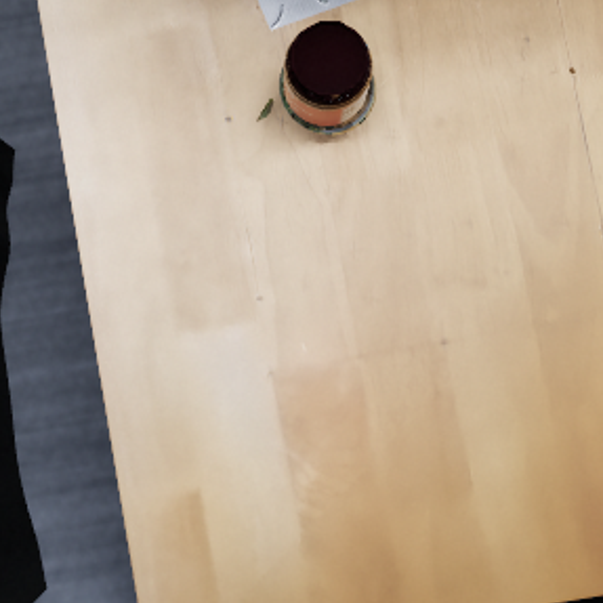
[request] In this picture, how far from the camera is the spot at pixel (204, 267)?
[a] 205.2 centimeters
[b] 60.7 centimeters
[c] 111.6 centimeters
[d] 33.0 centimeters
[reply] [c] 111.6 centimeters
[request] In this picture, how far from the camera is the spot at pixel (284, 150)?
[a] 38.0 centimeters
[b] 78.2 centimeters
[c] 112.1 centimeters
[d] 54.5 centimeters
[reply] [c] 112.1 centimeters
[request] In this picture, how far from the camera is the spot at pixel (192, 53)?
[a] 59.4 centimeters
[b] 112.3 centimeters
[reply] [b] 112.3 centimeters
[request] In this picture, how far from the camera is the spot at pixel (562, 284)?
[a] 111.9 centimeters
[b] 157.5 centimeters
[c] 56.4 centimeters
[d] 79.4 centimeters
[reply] [a] 111.9 centimeters
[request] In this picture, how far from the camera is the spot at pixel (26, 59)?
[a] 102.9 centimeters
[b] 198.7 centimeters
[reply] [b] 198.7 centimeters
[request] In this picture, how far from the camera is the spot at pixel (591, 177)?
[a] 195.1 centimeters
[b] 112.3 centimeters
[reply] [b] 112.3 centimeters
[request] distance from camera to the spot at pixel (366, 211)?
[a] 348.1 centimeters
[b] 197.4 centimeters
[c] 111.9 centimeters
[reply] [c] 111.9 centimeters
